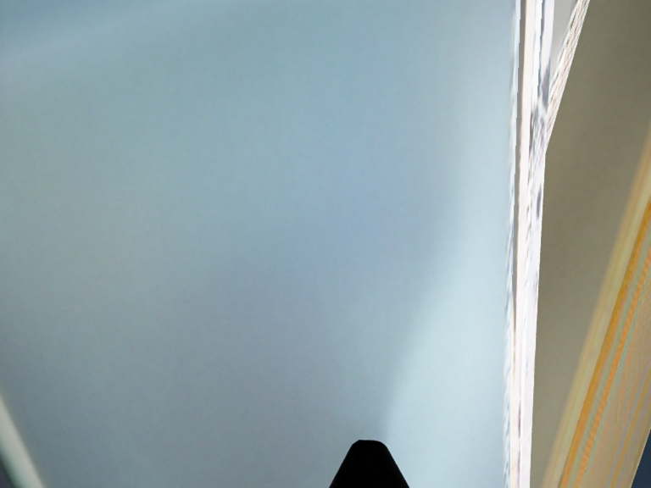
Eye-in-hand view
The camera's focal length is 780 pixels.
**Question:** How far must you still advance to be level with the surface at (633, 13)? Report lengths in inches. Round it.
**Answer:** roughly 4in

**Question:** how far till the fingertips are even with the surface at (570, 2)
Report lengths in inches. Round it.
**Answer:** roughly 2in

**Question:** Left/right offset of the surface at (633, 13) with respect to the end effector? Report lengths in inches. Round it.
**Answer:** 2in right

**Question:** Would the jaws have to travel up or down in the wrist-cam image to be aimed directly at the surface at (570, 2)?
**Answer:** up

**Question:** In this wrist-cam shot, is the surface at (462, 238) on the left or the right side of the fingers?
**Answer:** right

